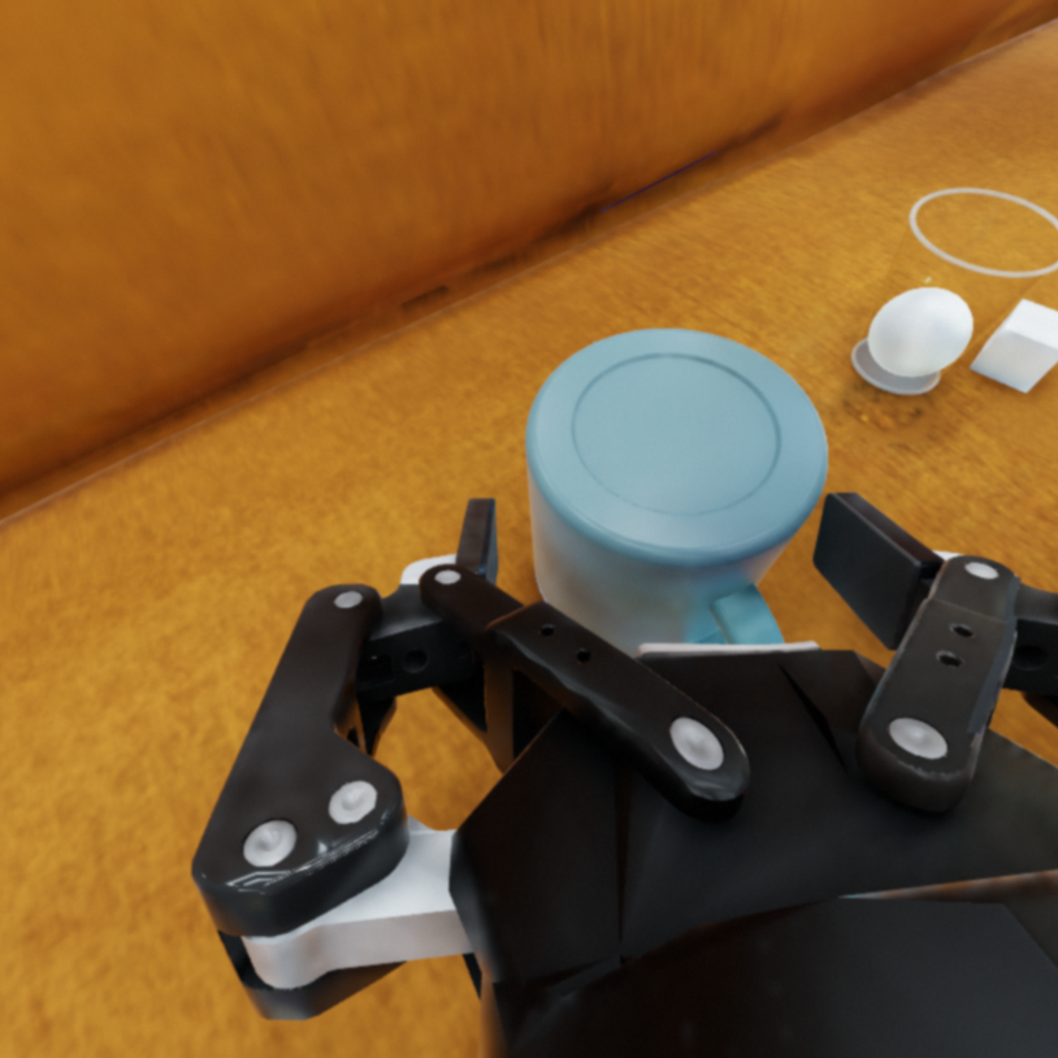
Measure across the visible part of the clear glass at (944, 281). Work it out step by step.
Physical size: about 4.9 cm
Opposite edges: (903, 238), (989, 329)
Size in the image = sqrt((989 - 903)^2 + (329 - 238)^2) = 125 px
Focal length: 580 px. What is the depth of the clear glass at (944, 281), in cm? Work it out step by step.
Depth = focal length * physical size / size in the image = 580 * 4.9 / 125 = 22.7 cm
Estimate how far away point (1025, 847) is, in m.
0.063
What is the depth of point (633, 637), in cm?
19.0
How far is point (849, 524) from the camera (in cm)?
13.9
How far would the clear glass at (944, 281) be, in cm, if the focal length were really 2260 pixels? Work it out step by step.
Depth = focal length * physical size / size in the image = 2260 * 4.9 / 125 = 88.6 cm
